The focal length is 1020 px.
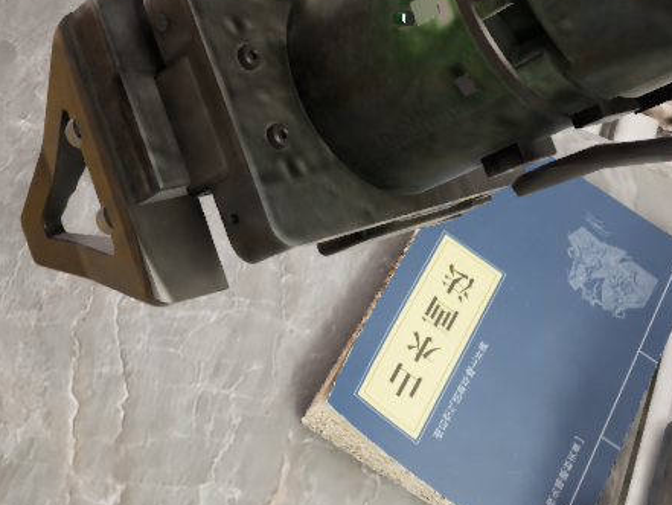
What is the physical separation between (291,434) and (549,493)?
0.115 metres

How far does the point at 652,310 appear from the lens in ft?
1.667

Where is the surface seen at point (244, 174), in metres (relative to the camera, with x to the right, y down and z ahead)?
(-0.019, -0.016, 0.206)

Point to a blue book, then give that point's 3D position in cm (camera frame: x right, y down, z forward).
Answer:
(459,374), at (5.4, 5.4, 46.1)

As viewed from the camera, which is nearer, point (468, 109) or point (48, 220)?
point (468, 109)

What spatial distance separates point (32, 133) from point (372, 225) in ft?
1.015

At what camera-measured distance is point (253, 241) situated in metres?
0.209

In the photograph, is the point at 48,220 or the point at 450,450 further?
the point at 450,450

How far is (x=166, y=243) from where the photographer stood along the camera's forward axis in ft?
0.726

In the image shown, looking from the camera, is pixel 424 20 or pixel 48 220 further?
pixel 48 220

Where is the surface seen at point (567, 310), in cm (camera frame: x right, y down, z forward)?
(10.9, 2.7, 49.3)

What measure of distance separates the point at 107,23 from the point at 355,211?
0.067 metres

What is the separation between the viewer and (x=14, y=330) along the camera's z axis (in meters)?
0.447

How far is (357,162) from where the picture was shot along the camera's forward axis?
0.225 metres

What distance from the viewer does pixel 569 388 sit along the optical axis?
0.478 m

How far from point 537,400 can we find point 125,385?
0.607 ft

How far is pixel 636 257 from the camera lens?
517 mm

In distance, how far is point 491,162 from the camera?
221 millimetres
